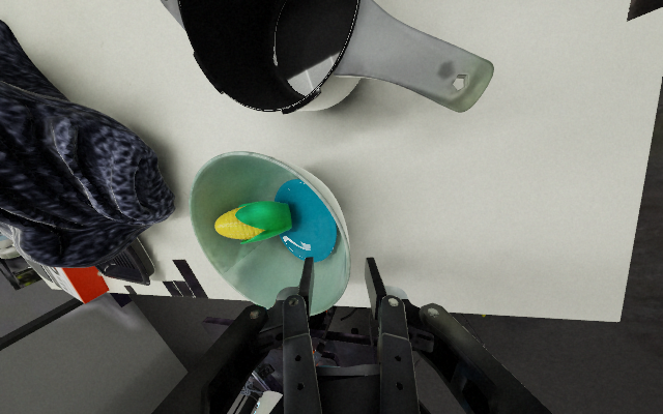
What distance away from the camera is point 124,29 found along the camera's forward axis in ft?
0.774

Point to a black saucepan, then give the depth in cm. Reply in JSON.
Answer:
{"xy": [307, 60], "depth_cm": 17.9}

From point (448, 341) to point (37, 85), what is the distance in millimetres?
619

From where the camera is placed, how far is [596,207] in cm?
15.2

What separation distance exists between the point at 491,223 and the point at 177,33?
38.5 cm

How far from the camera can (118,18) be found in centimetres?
23.3

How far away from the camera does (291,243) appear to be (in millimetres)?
248

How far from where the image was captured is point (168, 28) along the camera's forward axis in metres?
0.216

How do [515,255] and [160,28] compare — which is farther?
[160,28]

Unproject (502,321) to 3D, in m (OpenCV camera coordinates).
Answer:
(0.924, 0.617, 1.041)

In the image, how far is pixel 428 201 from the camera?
0.193 metres

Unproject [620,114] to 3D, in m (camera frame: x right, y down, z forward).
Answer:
(0.194, -0.062, 0.130)

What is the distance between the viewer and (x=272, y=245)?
0.254 metres

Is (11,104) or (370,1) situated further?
(11,104)

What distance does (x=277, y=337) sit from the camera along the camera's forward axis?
99mm

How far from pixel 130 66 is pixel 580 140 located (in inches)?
19.00

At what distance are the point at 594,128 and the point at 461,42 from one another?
0.366 feet

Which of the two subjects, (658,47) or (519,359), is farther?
(519,359)
